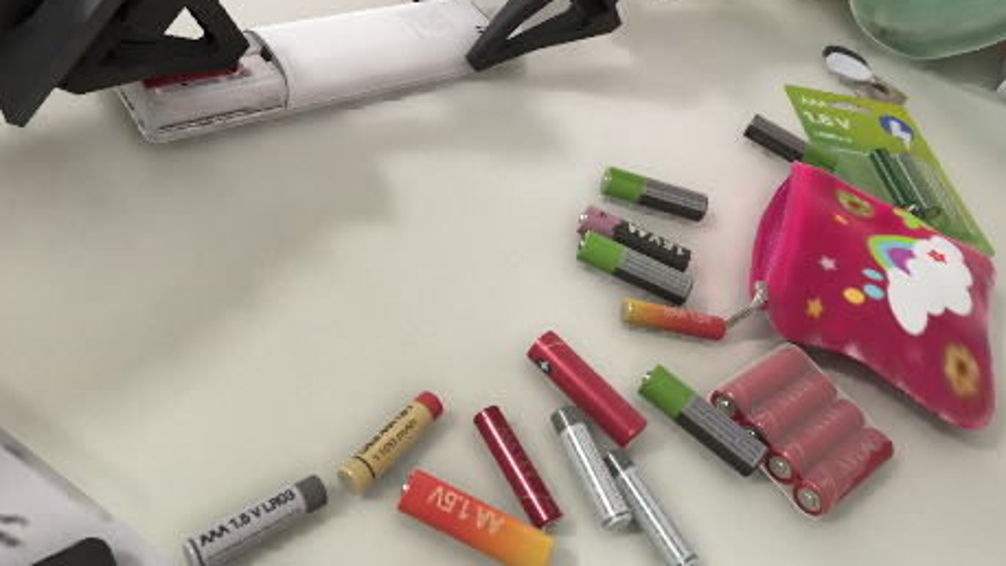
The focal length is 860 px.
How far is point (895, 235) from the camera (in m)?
0.391
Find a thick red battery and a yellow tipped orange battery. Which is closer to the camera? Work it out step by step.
Thick red battery: at (555, 354), depth ≈ 31.6 cm
Yellow tipped orange battery: at (432, 510), depth ≈ 26.4 cm
Depths: 26.4 < 31.6
Answer: yellow tipped orange battery
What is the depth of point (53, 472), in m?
0.253
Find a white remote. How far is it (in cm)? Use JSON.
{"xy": [375, 44], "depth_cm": 40.3}
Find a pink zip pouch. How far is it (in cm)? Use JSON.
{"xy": [851, 303], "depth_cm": 35.4}
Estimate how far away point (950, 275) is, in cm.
37.5
